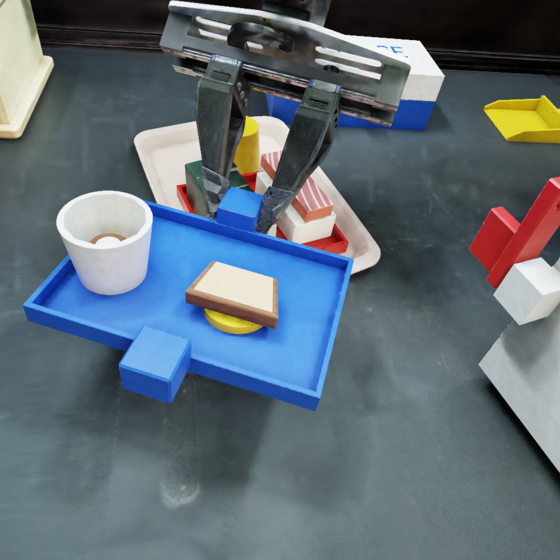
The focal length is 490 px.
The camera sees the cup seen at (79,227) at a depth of 25.9 cm.
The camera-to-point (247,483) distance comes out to 26.6 cm.
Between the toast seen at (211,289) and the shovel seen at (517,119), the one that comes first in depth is the toast.
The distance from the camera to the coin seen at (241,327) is 25.2 cm.
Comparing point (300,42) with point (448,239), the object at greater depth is point (448,239).
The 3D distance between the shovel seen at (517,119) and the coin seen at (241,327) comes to 49.0 cm.
